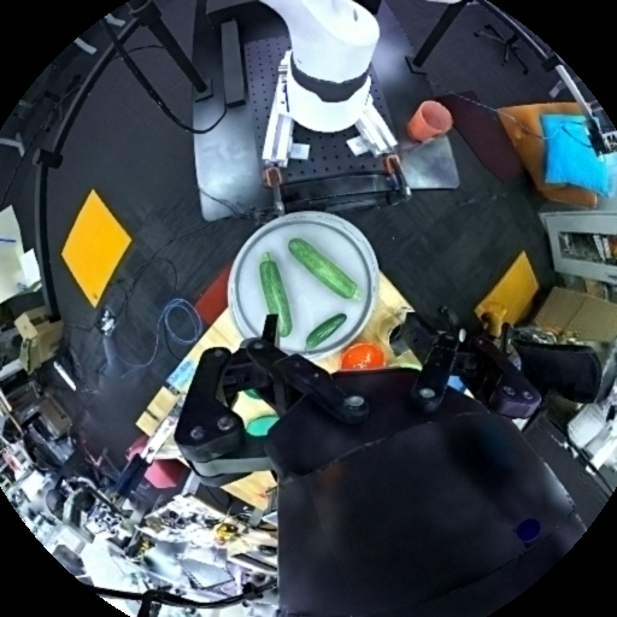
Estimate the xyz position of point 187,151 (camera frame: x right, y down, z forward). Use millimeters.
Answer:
(-709, -921, 1109)

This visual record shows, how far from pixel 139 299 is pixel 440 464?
1690 mm

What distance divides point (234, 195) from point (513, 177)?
74.14 inches

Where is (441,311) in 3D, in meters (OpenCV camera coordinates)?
(0.782, 0.018, 1.297)

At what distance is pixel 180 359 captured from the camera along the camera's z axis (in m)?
1.403

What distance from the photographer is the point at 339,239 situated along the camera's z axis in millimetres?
520

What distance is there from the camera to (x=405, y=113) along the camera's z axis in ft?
1.369

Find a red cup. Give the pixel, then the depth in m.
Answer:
(429, 118), 0.391 m

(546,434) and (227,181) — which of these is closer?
(227,181)

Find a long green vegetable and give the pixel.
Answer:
[270, 272]

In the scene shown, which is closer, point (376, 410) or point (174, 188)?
point (376, 410)

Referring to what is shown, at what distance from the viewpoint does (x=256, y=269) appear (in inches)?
20.98

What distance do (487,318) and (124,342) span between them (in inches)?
96.42

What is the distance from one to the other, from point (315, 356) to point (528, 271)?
180.8 cm

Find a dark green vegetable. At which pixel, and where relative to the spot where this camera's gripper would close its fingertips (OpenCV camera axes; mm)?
(336,322), offset (38, 24, 365)

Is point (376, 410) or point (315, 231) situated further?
point (315, 231)

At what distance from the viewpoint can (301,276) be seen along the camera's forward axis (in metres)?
0.538

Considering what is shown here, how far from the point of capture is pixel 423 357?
0.437 ft

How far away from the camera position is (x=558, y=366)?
0.624 m

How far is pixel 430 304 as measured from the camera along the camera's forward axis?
1.337m
